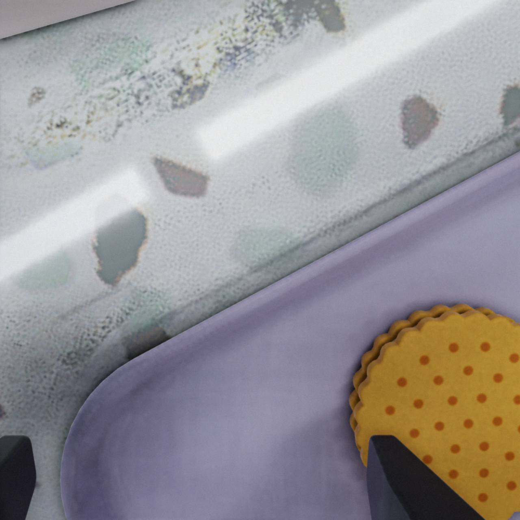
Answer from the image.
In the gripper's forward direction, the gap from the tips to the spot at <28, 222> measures 4.3 centimetres.
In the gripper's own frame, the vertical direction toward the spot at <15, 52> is up.
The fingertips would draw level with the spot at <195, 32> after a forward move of 5.3 centimetres.
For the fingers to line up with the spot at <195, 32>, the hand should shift 0.4 centimetres to the left.
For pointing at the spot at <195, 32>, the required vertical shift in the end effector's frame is up.
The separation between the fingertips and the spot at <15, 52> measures 9.4 centimetres.
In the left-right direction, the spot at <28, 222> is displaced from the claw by 4.1 centimetres to the left.
